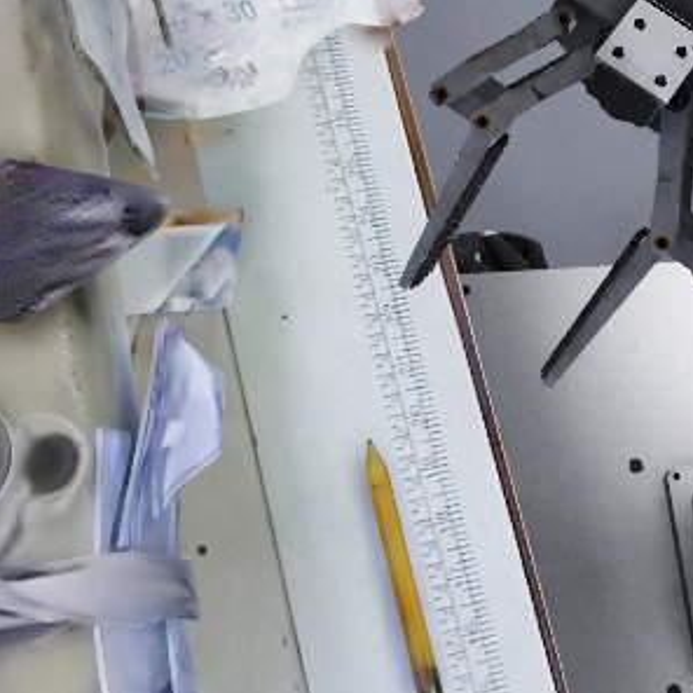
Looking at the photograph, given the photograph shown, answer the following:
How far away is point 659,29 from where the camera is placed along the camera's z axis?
15.08 inches

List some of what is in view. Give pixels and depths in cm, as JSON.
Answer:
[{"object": "orange pencil", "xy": [424, 661], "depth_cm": 52.6}, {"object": "folded paper notes", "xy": [174, 453], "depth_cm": 33.3}]

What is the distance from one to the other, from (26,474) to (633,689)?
764mm

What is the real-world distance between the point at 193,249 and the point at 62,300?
24.8 cm

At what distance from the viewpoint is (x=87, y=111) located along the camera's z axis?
1.265ft

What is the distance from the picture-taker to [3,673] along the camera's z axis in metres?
0.30

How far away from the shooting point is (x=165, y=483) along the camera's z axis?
32.8cm

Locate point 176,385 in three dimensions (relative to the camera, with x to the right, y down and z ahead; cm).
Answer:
(-4.6, 1.0, 33.9)

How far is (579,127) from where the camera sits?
147.2 cm

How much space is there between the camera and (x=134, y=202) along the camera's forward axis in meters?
0.33

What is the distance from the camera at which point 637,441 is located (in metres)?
1.03

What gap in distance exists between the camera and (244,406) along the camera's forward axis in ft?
1.84

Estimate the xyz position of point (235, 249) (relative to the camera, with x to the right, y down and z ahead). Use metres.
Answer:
(-0.051, -0.046, 0.582)

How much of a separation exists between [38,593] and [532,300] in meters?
0.80
